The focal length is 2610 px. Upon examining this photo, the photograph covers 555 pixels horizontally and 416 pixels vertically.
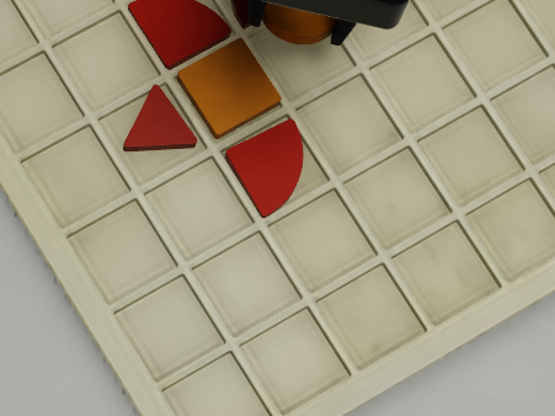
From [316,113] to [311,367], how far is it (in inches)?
3.41

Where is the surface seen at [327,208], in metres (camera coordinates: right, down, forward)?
(0.016, 0.000, 0.856)

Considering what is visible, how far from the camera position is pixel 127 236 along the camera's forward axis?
0.84 m

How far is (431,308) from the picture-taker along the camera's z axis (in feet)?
2.79

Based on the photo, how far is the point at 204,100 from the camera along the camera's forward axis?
0.86 meters

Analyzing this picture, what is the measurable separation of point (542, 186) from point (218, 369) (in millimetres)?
125

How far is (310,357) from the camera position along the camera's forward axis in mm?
840

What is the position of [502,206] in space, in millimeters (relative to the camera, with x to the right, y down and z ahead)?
(74, -1, 864)

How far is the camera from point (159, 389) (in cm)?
82.7

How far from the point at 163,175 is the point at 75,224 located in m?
0.03

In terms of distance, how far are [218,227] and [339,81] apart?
6.5 cm

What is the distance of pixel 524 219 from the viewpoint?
34.00 inches

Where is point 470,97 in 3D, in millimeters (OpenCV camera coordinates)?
(64, -37, 874)

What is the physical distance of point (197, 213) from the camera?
849 millimetres

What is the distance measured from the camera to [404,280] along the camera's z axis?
84.9 centimetres

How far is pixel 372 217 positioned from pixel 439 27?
2.79 inches

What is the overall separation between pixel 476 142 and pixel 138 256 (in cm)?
12.0

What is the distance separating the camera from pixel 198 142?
33.74 inches
